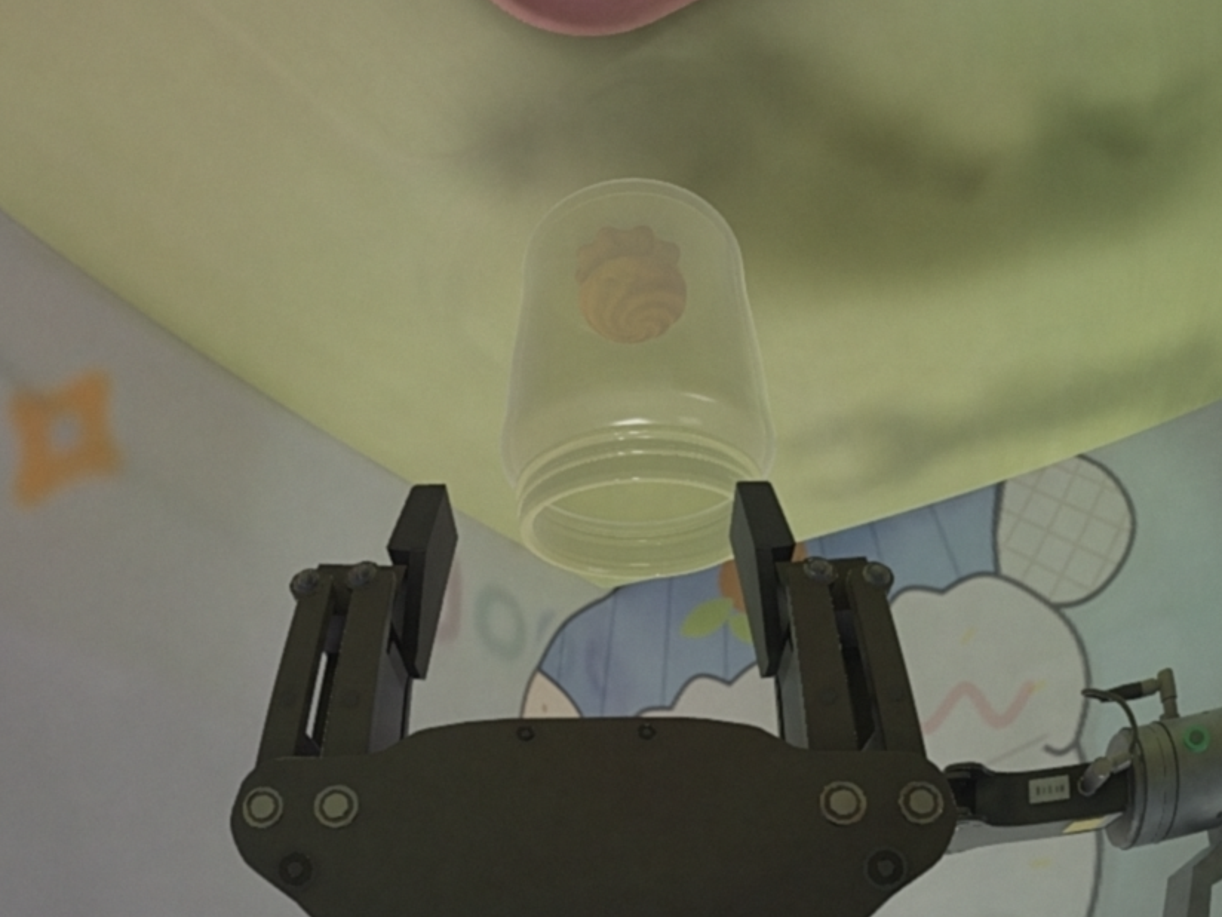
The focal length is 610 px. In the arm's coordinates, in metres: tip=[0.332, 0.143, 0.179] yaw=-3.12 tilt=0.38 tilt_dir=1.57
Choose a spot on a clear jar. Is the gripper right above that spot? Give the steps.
Clear jar: at (607, 324)
Where the gripper would land: (598, 159)
Offset right in the image ~ 0.003 m
Offset up in the image ~ -0.007 m
Image right, in the arm's axes = (cos(yaw), sin(yaw)) = (cos(-3.12), sin(-3.12)) = (-1.000, -0.022)
Image up, in the arm's axes = (-sin(yaw), cos(yaw)) = (0.022, -1.000)
Move = offset right * image right + offset up * image up = 0.003 * (-1.000, -0.022) + (-0.007) * (0.022, -1.000) = (-0.003, 0.007) m
New position = tip + move = (0.332, 0.143) + (-0.003, 0.007) = (0.329, 0.150) m
Distance to move = sqrt((-0.003)**2 + 0.007**2) = 0.008 m
Lined up (within 0.02 m)? 0.008 < 0.02, so yes
